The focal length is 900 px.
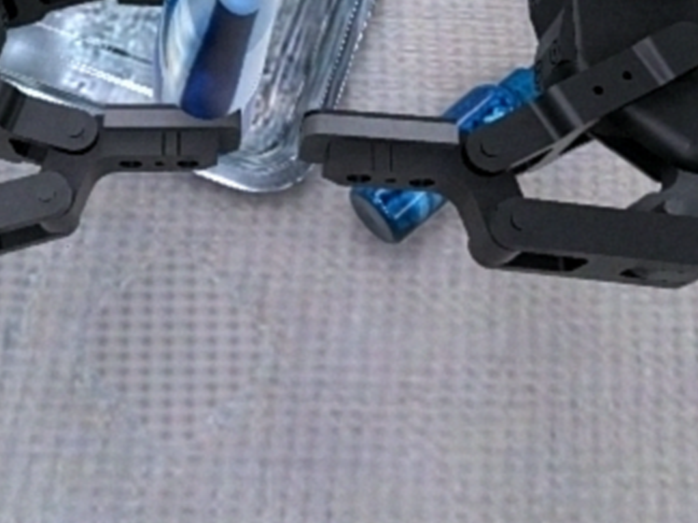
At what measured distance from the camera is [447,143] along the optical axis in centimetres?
22.1

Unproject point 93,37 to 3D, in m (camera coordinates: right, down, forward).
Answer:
(-0.150, -0.132, 0.509)

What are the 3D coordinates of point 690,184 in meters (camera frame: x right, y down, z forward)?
(0.085, -0.020, 0.235)

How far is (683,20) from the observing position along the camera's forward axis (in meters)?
0.24

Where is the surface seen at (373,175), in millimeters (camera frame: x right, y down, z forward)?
(6, -22, 224)

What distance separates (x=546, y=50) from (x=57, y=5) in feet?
0.48

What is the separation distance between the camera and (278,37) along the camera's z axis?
1.729 ft

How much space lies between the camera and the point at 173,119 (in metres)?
0.24

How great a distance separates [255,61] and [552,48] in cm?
7.9

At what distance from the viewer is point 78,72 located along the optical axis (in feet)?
1.65

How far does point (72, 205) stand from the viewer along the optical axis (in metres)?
0.23

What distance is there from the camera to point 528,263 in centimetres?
23.6

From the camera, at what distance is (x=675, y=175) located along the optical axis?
23.7 cm

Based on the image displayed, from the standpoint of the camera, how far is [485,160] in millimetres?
220
